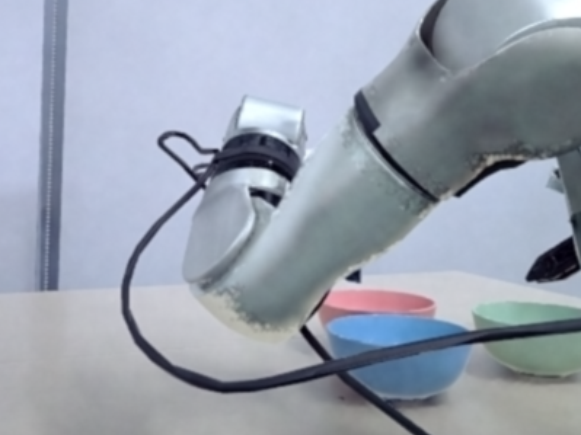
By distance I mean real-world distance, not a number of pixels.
* **Euclidean the spot at (565, 413)–the spot at (179, 6):** 1.00 m
* **distance from camera to the spot at (360, 402):** 0.68 m
* **the spot at (546, 230) distance to camera:** 1.79 m
